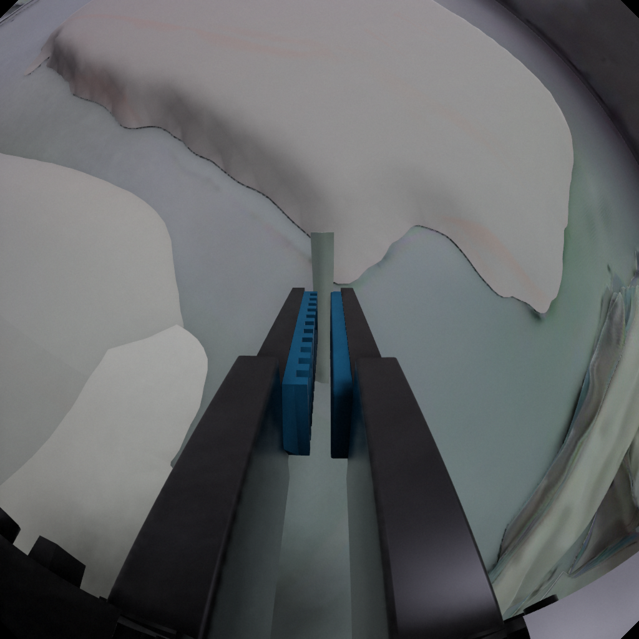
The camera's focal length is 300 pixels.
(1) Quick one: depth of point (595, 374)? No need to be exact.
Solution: Roughly 18 cm
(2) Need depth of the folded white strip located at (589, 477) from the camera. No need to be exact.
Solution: Roughly 15 cm
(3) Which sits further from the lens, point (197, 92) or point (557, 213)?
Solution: Point (557, 213)
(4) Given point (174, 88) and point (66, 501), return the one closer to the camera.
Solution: Point (66, 501)
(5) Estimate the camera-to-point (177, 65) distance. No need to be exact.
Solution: Roughly 12 cm
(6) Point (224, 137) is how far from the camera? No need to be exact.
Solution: Roughly 13 cm
